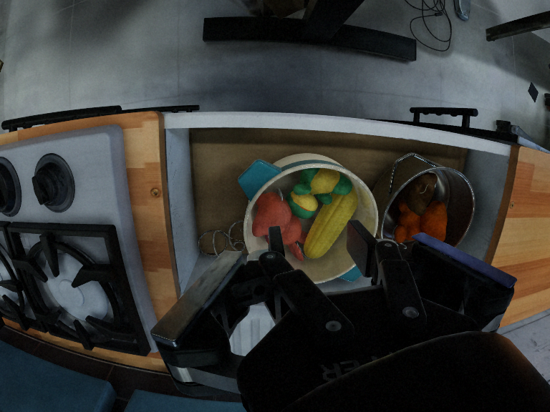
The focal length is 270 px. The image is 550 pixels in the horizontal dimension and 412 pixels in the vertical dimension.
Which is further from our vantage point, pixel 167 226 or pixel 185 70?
pixel 185 70

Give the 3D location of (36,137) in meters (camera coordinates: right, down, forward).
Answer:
(-0.210, -0.060, 0.170)

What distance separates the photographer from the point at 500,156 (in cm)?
21.9

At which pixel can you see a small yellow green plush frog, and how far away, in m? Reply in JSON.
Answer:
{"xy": [303, 203], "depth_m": 0.261}

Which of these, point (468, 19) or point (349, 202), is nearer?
point (349, 202)

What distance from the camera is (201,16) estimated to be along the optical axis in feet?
2.024

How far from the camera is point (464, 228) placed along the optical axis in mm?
264

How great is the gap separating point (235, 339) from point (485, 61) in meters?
1.097

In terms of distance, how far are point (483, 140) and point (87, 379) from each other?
464 millimetres

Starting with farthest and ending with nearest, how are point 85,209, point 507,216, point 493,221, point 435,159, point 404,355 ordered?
point 435,159 > point 493,221 > point 507,216 > point 85,209 > point 404,355

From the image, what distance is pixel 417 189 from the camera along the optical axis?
0.778ft

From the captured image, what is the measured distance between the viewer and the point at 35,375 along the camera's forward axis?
17.1cm

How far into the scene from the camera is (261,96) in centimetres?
70.2

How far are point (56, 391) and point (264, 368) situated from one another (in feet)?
0.915

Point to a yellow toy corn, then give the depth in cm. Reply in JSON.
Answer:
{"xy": [339, 219], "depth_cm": 26.7}

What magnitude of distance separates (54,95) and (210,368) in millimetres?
1022

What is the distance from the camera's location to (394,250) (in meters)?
0.120

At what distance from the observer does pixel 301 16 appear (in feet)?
2.063

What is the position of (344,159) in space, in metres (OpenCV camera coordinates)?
(0.074, -0.050, 0.280)
